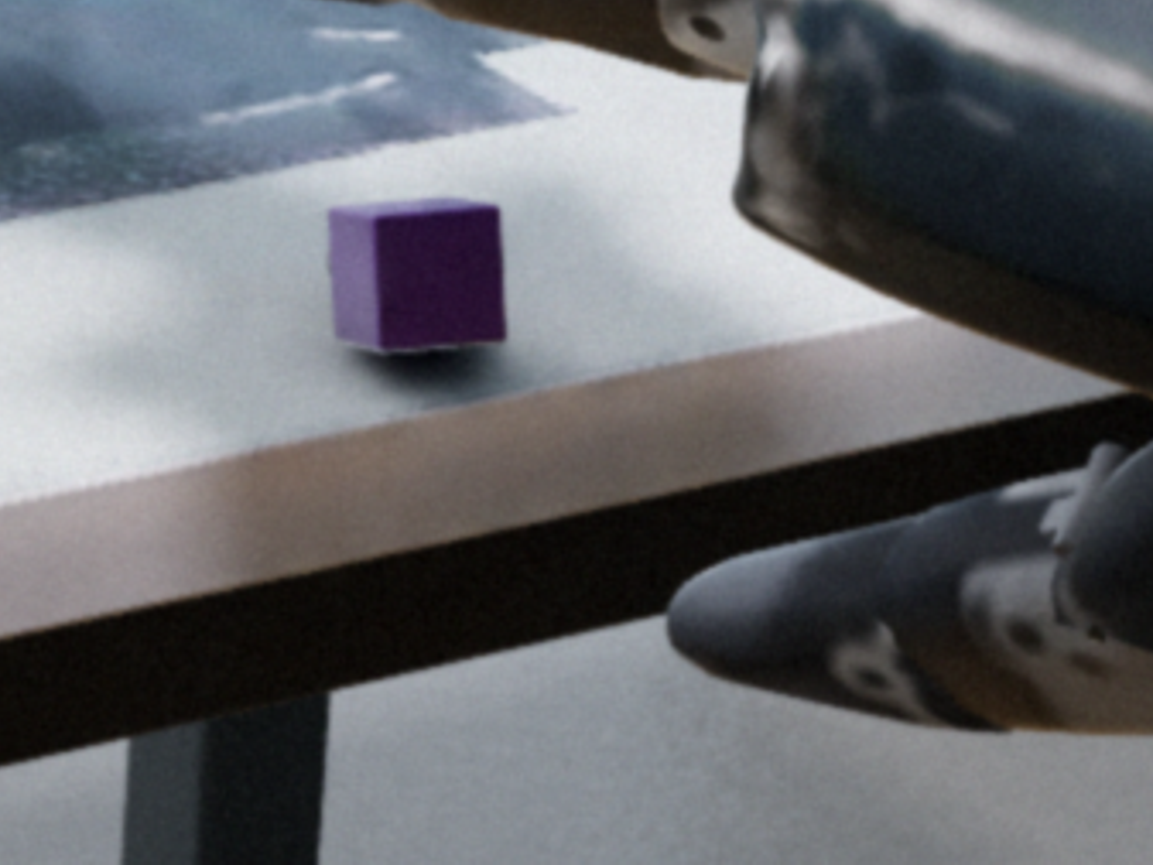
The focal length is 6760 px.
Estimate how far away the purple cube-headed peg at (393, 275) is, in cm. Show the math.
Real size ≈ 2.2 cm
Edges: (331, 279), (502, 270)
Apparent size = sqrt((502 - 331)^2 + (279 - 270)^2) = 171 px
Depth = focal length * real size / apparent size = 6760 * 2.2 / 171 = 87.0 cm
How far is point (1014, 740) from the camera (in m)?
2.51
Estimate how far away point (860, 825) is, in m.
2.44
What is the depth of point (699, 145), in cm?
91.0
